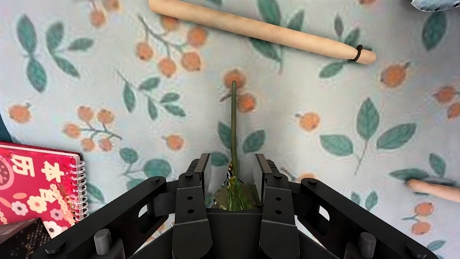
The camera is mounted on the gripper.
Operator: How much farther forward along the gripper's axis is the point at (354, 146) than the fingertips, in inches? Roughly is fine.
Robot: 3 in
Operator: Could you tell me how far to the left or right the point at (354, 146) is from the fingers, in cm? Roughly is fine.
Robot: right: 15 cm
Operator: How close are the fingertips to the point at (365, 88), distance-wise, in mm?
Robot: 178 mm
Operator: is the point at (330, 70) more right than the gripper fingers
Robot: yep
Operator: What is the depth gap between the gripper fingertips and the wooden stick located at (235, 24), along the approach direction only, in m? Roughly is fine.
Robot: 0.06 m
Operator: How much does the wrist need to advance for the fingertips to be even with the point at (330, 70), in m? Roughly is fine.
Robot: 0.08 m
